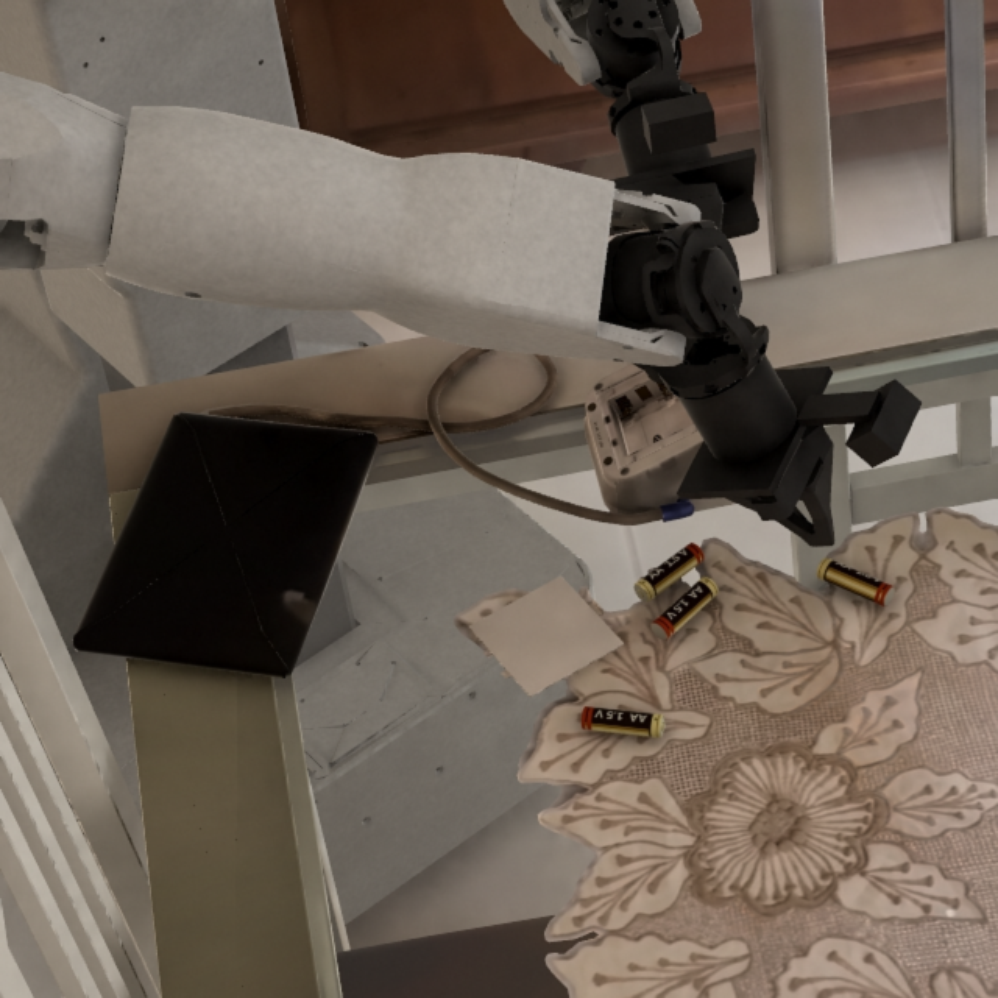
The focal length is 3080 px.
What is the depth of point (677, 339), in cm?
175.0
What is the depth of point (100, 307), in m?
2.35
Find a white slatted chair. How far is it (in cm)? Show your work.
Position in the image: (794, 142)
Endpoints: (761, 137), (829, 133)
Size in the image = sqrt((829 - 761)^2 + (137 - 133)^2) = 68 px
True size: about 4.6 cm
Distance = focal length * true size / size in the image = 3080 * 4.6 / 68 = 208.4 cm
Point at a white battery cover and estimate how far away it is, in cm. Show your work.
Position in the image: (560, 646)
Endpoints: (499, 662), (600, 605)
Size in the image = sqrt((600 - 499)^2 + (662 - 605)^2) = 116 px
True size: about 7.5 cm
Distance = focal length * true size / size in the image = 3080 * 7.5 / 116 = 199.1 cm
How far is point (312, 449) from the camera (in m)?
2.03
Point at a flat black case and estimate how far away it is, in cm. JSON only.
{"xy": [287, 502], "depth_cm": 199.7}
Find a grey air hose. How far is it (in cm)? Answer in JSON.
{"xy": [506, 485], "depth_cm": 200.5}
